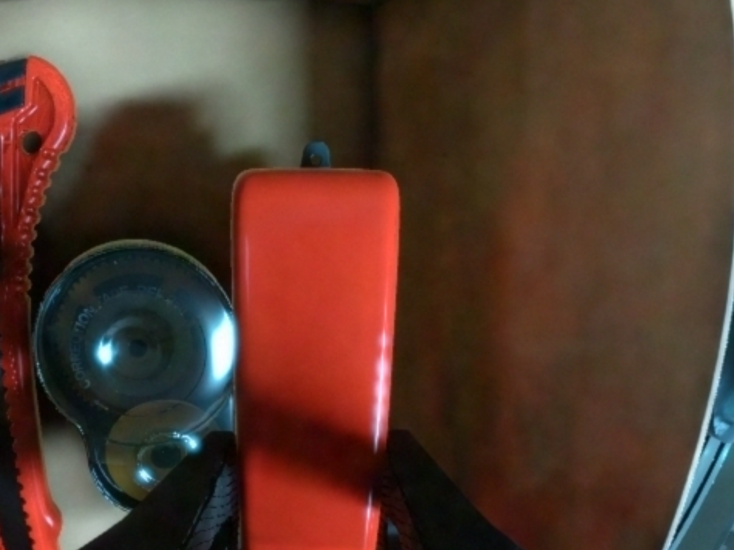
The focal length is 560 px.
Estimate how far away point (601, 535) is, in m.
0.068
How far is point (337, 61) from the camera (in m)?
0.132
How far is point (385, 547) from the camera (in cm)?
7.9
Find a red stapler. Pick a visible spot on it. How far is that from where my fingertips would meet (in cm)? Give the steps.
Where the fingertips would meet: pixel (308, 452), depth ≈ 9.4 cm
Red stapler: pixel (320, 476), depth ≈ 7.5 cm
Forward = object depth − fingertip depth = 7.5 − 9.4 = -1.9 cm
Right of the fingertips ≈ 0.1 cm
Down from the fingertips ≈ -0.3 cm
Straight-line distance = √(forward² + right² + down²) = √((-1.9)² + 0.1² + (-0.3)²) = 1.9 cm
